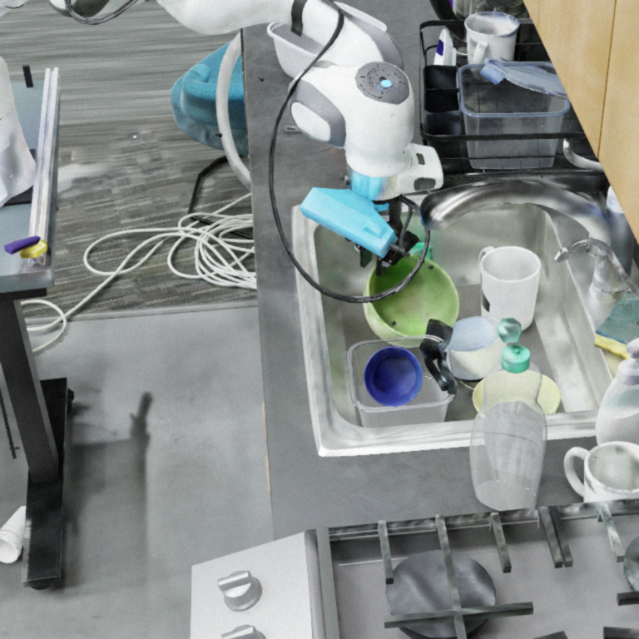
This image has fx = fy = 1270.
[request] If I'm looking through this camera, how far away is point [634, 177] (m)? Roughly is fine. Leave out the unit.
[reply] 1.0
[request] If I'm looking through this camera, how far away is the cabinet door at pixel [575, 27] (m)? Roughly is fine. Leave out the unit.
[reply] 1.2
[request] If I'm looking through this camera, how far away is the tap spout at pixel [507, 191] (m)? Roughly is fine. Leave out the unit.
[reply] 1.6
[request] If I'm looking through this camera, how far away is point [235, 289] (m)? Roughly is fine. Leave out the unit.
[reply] 3.2
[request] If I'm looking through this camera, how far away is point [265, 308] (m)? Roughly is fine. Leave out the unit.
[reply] 1.8
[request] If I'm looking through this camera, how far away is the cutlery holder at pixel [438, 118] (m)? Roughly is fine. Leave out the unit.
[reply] 1.9
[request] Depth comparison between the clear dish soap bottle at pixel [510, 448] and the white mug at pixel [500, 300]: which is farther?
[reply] white mug
